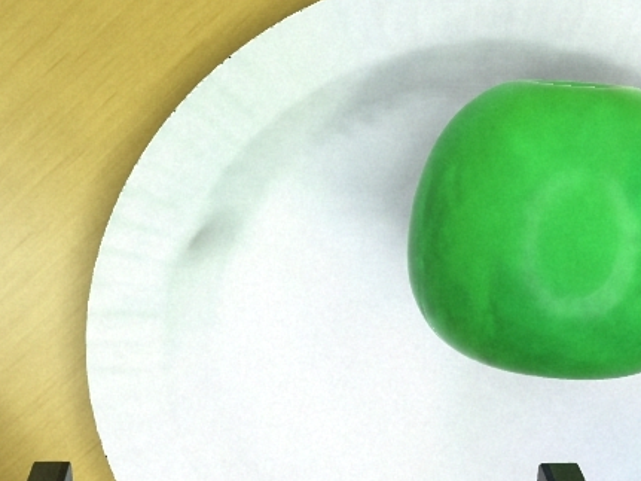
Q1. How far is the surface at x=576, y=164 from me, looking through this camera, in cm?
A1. around 24.0 centimeters

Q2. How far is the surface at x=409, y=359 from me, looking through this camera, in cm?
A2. around 32.8 centimeters

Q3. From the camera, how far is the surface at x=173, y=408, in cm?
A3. around 31.8 centimeters

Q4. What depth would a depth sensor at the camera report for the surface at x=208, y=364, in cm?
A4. around 32.4 centimeters

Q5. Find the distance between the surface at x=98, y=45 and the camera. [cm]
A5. around 29.8 centimeters

